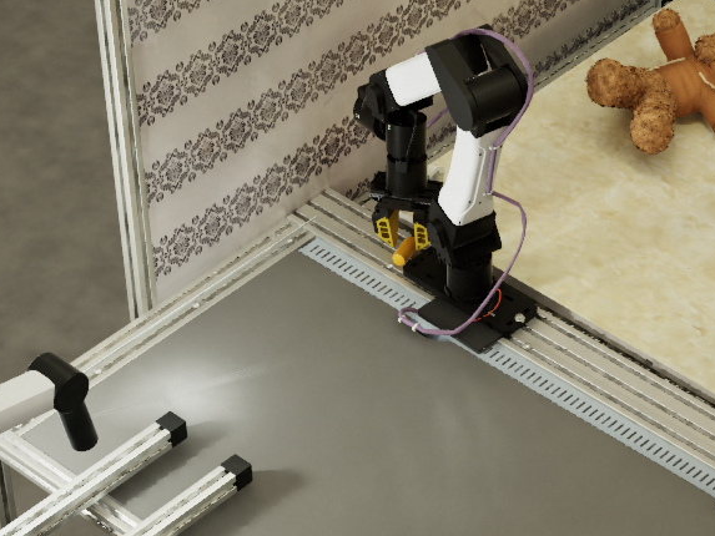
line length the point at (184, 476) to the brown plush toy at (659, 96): 0.97 meters
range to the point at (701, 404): 4.15 meters
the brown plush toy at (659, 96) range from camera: 4.54 meters
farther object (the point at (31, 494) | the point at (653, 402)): the point at (31, 494)
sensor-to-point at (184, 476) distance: 4.08 meters
